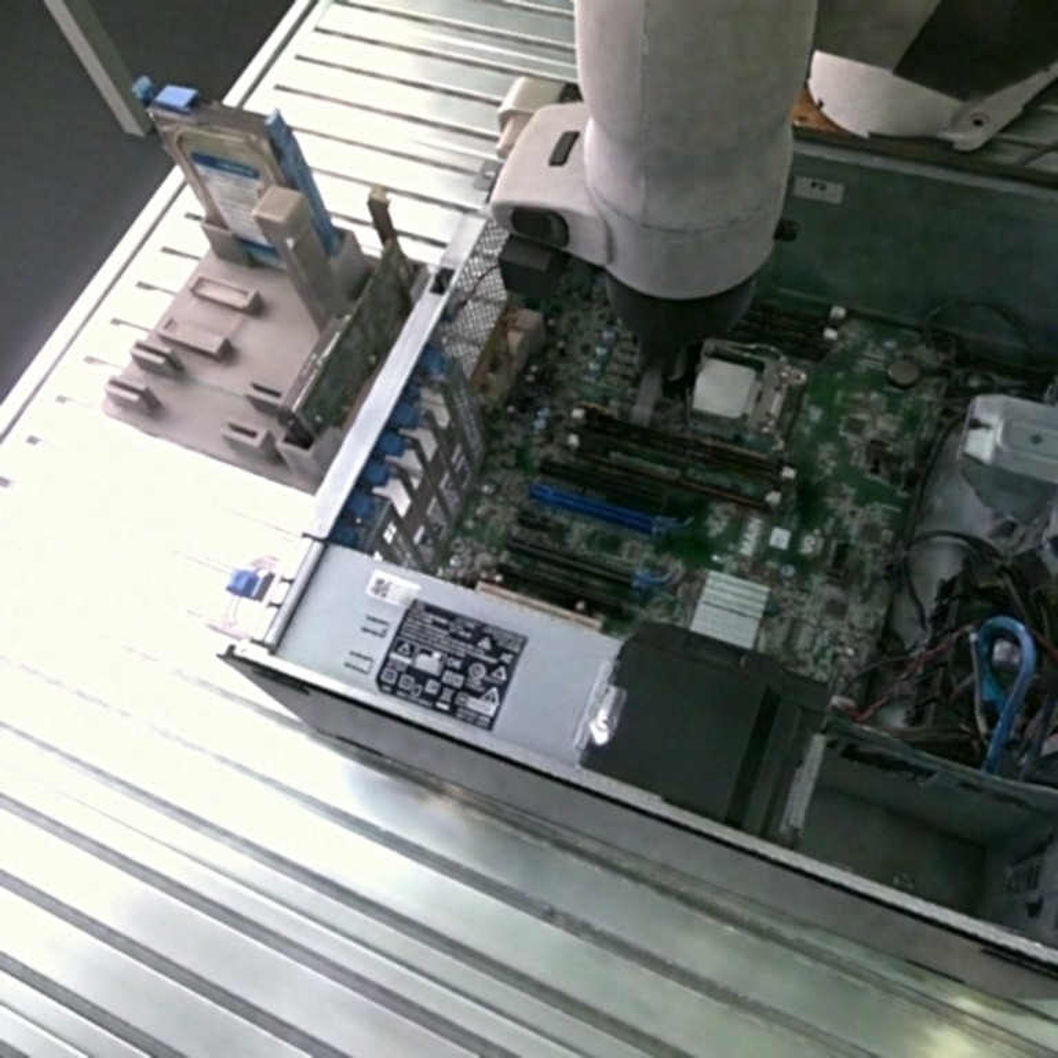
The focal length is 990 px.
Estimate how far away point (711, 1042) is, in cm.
54.8
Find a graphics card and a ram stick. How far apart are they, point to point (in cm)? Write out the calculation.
Graphics card: pixel (354, 340), depth ≈ 69.9 cm
Ram stick: pixel (683, 471), depth ≈ 65.0 cm
Gap across the image ≈ 24.5 cm
Depth gap = 69.9 − 65.0 = 4.9 cm
Total distance = √(gap across the image² + depth gap²) = √(24.5² + 4.9²) = 25.0 cm
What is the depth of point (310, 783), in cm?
63.6
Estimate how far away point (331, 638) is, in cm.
49.3
